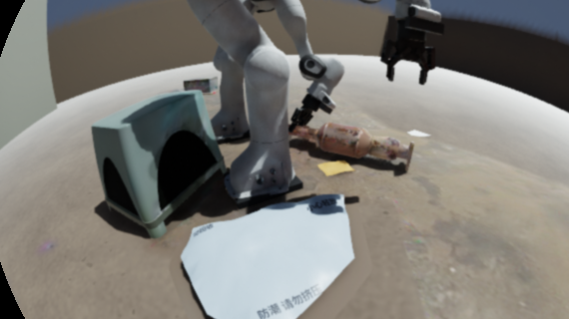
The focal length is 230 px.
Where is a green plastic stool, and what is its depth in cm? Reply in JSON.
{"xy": [175, 138], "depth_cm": 52.3}
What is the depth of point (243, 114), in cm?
98.5
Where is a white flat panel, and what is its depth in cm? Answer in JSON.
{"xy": [251, 264], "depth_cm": 39.3}
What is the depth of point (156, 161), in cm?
46.1
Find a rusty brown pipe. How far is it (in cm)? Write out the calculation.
Pixel: (324, 137)
Edge pixels: (295, 128), (412, 155)
Span in the image = √((412 − 295)² + (155 − 128)²) = 120 px
Real span ≈ 46.1 cm
Depth = focal length × real span ÷ span in the image = 230 × 46.1 ÷ 120 = 88.4 cm
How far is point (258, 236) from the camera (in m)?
0.441
